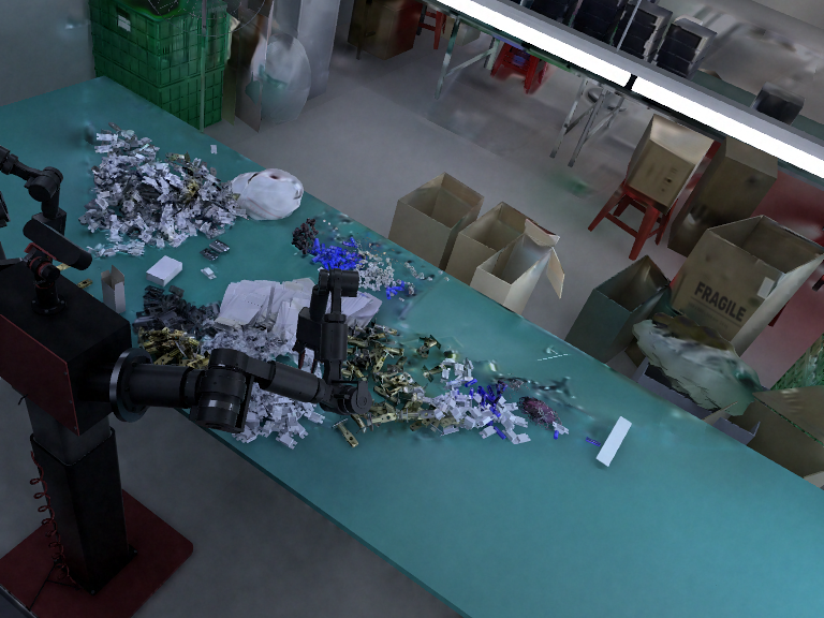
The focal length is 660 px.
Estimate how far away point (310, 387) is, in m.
1.576
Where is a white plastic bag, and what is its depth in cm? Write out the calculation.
Position in the image: (260, 200)
Edges: (233, 201), (303, 188)
Apparent size = sqrt((303 - 233)^2 + (201 - 188)^2) = 71 px
Real size: about 28.5 cm
Distance from the camera = focal length * real size / apparent size = 660 * 28.5 / 71 = 264.9 cm
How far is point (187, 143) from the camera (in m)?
2.960
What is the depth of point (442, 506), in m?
1.935
